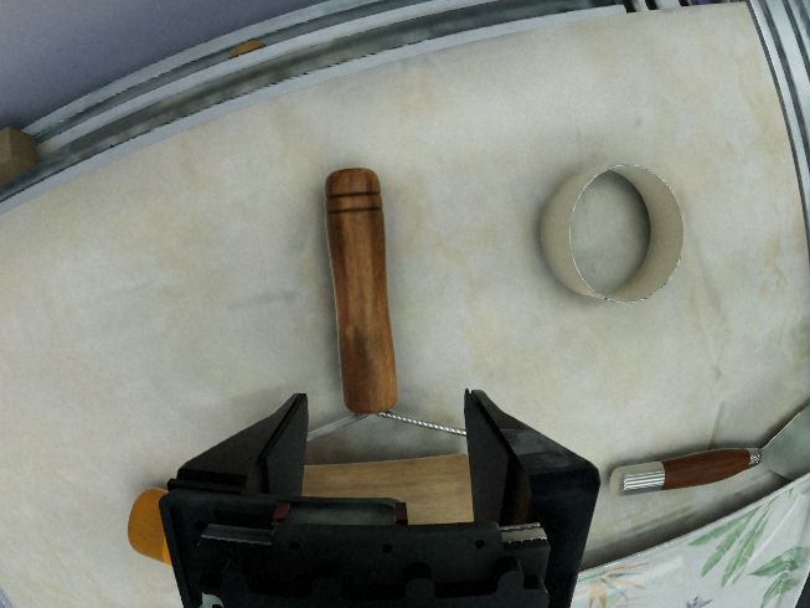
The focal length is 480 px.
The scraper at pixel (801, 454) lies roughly 35 cm from the fingertips.
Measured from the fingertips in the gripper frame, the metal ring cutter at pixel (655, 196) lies 14 cm right, 10 cm up and 4 cm forward.
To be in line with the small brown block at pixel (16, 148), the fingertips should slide 25 cm left.
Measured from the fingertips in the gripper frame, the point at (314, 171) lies 3 cm left, 11 cm up and 6 cm forward.
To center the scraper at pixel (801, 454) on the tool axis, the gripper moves 33 cm right and 9 cm down.
